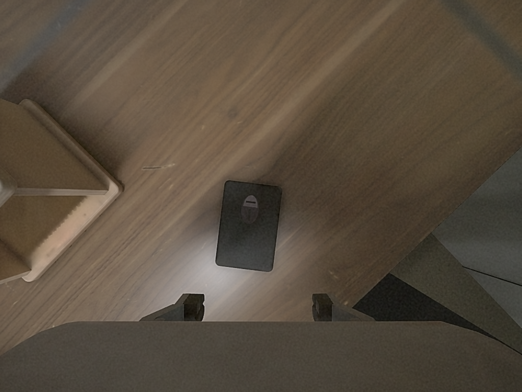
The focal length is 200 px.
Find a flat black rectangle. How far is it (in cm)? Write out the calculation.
Pixel: (249, 209)
Endpoints: (243, 268), (253, 183)
Size in pixels = √((253 - 243)² + (268 - 183)²) = 86 px
True size ≈ 9.8 cm
Distance = focal length × true size / size in pixels = 200 × 9.8 / 86 = 22.8 cm
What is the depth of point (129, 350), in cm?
7.9
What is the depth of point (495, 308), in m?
1.098
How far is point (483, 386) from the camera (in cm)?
6.4
